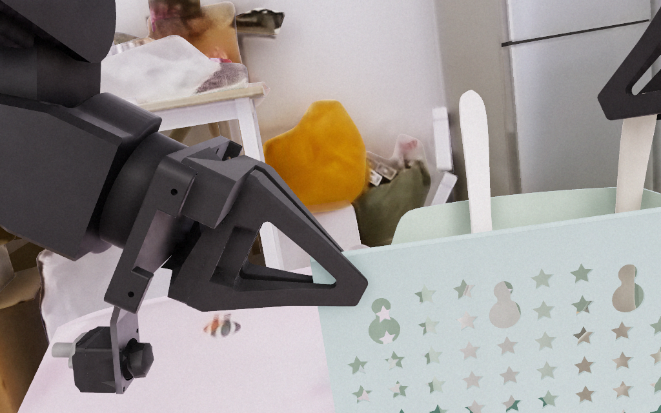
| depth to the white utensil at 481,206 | 29.0 centimetres. |
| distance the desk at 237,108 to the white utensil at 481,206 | 81.8 centimetres. |
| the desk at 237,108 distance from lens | 102.9 centimetres. |
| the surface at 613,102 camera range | 24.2 centimetres. |
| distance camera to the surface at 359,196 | 216.4 centimetres. |
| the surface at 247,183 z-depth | 20.9 centimetres. |
